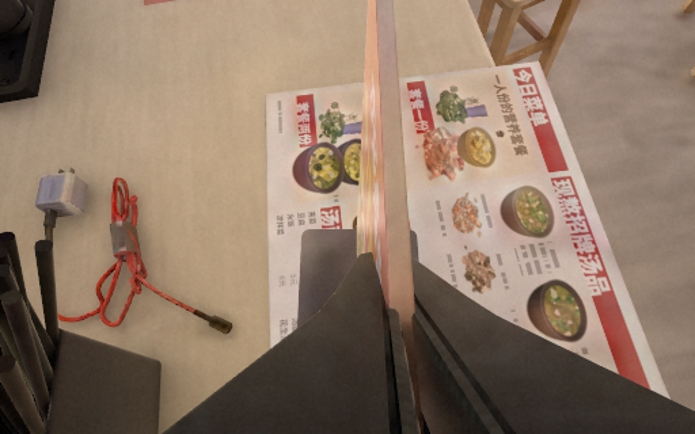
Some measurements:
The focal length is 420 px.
From this vantage point, how far off is the charger plug near [68, 202]?
(A) 386 mm (B) 668 mm (C) 1156 mm
A

distance camera the chopstick near [10, 384]
(A) 154 mm (B) 238 mm
A

depth check: point [486, 40] vs point [553, 206], which is farther
(A) point [553, 206] (B) point [486, 40]
B

If I'm looking through this camera, how far away is the red charging cable near [126, 250]?
(A) 185 mm (B) 365 mm
B

Please estimate how far point [486, 40] lies from the charger plug near [68, 202].
(A) 6185 mm (B) 2335 mm (C) 3800 mm (D) 1434 mm
D

Would point [458, 163] be more than 900 mm from the camera in this shot?
(A) No (B) Yes
A

Let me know the depth of point [645, 217].
(A) 483 mm (B) 748 mm (C) 312 mm (D) 1157 mm
D

